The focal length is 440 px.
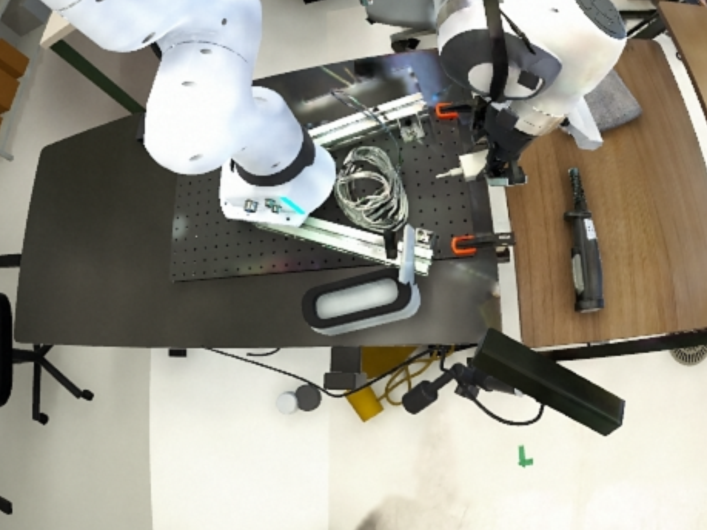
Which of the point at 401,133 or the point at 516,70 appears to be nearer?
the point at 516,70

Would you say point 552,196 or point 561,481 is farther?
point 561,481

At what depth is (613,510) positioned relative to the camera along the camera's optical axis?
1.143 metres

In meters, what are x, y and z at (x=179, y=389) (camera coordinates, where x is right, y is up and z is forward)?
(-0.668, -0.483, 1.562)

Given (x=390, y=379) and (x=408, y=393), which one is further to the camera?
(x=390, y=379)

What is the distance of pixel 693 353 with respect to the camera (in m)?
1.196

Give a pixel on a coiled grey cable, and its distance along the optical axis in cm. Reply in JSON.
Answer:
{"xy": [382, 159], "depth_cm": 78.5}

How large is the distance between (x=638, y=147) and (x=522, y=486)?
1075 millimetres

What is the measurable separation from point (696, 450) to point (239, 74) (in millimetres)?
1717

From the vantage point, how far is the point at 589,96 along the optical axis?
735 mm

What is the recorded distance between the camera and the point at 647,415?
1195 mm

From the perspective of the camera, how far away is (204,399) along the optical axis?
1.531 metres

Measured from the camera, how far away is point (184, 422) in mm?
1526

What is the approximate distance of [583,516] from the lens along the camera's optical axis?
3.820ft

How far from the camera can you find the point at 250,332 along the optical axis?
79.8 centimetres

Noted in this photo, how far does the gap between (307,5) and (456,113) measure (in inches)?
59.67

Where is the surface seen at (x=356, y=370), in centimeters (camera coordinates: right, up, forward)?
(0.6, -17.5, 71.8)

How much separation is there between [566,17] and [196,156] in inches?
14.67
